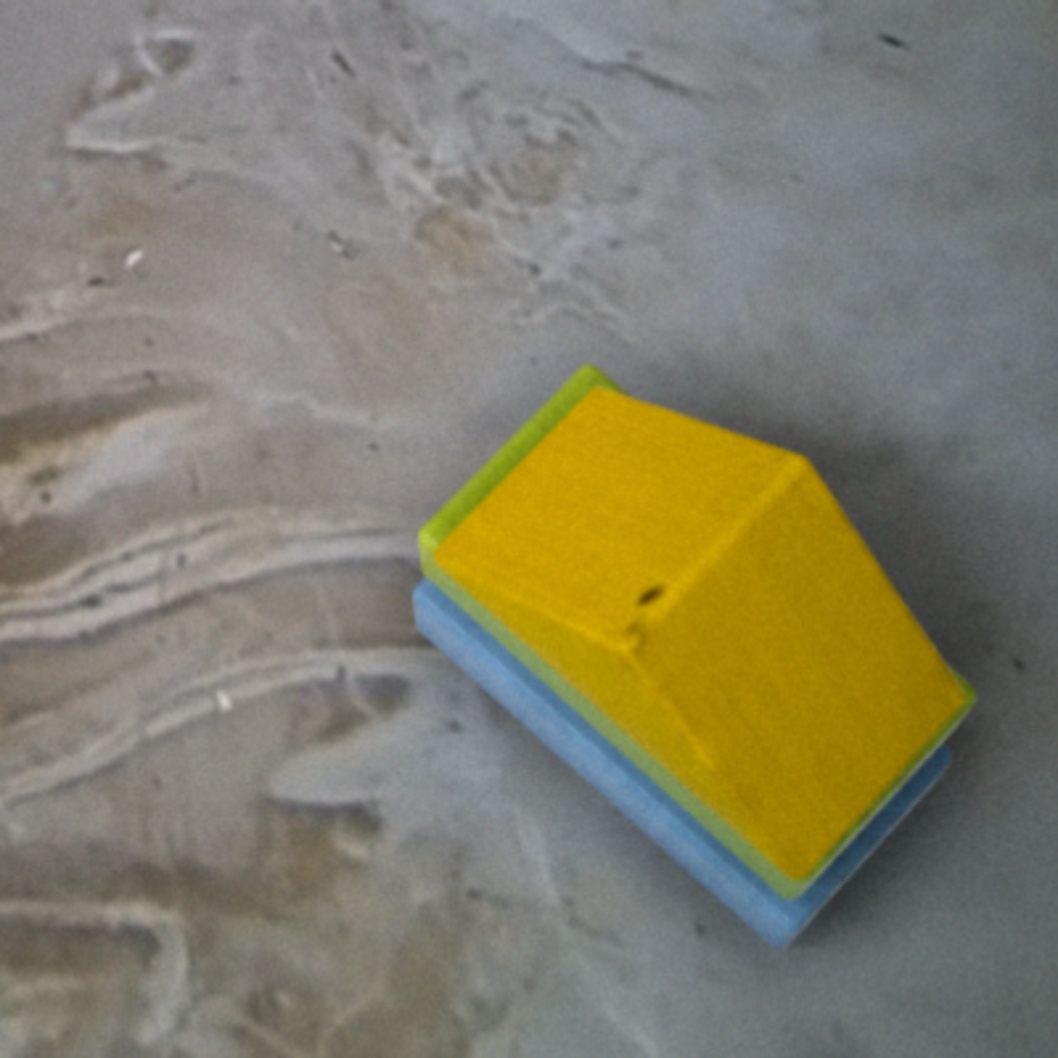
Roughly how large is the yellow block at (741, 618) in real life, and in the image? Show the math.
Physical size ≈ 5.3 cm
Edges: (542, 441), (906, 766)
Apparent size = √((906 - 542)² + (766 - 441)²) = 488 px
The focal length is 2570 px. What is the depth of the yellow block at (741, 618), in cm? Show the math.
Depth = focal length × physical size / apparent size = 2570 × 5.3 / 488 = 27.9 cm
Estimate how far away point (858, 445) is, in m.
0.323
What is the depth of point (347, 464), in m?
0.328
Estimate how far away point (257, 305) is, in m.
0.336
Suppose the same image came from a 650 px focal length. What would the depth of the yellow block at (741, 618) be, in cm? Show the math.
Depth = focal length × physical size / apparent size = 650 × 5.3 / 488 = 7.1 cm
